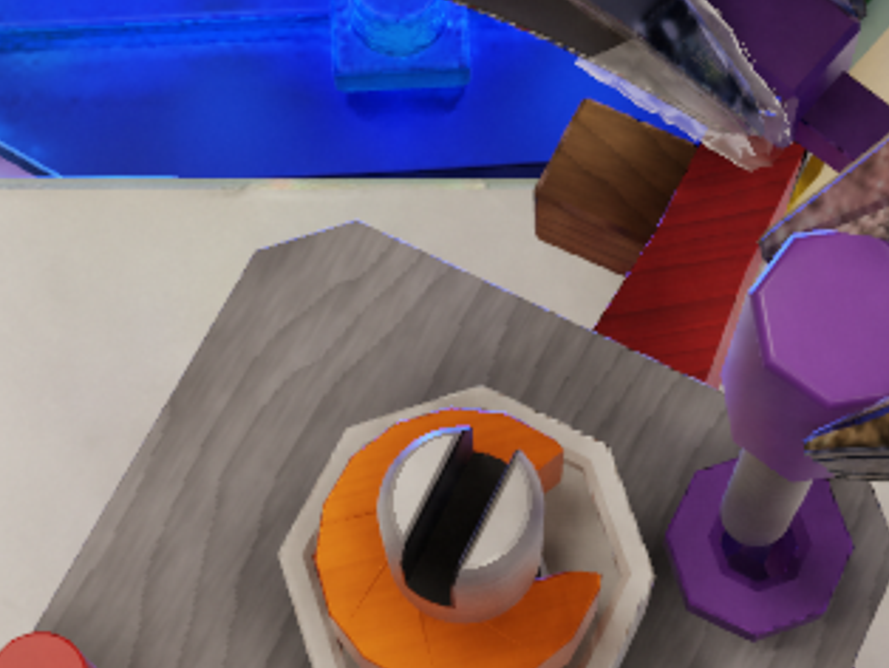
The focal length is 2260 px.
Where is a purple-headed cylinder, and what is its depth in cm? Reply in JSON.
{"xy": [796, 352], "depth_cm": 16.5}
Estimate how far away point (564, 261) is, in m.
0.447
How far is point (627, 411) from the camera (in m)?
0.239
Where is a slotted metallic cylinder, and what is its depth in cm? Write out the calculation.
Location: (465, 539)
Opposite edges: (380, 525), (543, 525)
Apparent span = 543 - 380 = 163 px
Physical span ≈ 1.4 cm
Distance from the camera = focal length × physical span / apparent span = 2260 × 1.4 / 163 = 19.4 cm
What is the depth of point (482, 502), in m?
0.199
